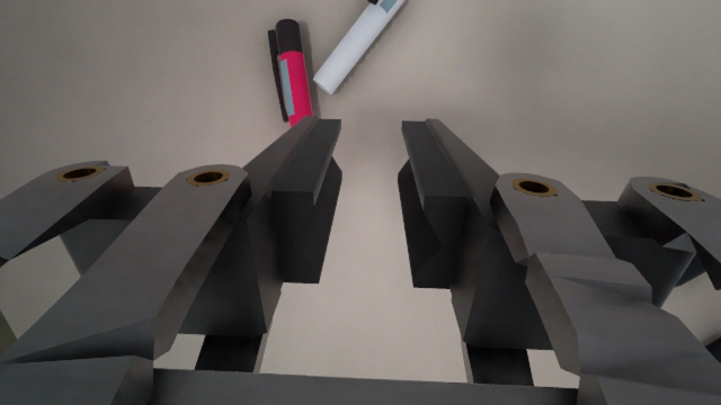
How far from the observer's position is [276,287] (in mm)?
62

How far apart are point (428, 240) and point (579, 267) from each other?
1.46 inches

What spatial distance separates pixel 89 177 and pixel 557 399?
6.2cm

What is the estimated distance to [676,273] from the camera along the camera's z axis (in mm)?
46

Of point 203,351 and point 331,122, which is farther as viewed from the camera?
point 331,122

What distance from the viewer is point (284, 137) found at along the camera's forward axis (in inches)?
3.20

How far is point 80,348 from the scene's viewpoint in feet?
0.074

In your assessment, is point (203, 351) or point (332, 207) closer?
point (203, 351)

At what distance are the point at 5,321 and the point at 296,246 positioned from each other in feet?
1.421

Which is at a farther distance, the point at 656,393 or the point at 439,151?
the point at 439,151

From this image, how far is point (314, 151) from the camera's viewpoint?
7.5 centimetres

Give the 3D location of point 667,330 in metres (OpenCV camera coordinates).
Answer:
(0.023, 0.010, 0.024)

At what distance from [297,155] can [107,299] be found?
0.051 metres

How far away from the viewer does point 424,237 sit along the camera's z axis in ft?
0.227

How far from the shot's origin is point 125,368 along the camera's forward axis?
0.81 inches

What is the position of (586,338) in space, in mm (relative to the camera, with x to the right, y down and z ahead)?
(17, 10, 23)

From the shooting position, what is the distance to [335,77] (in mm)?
139
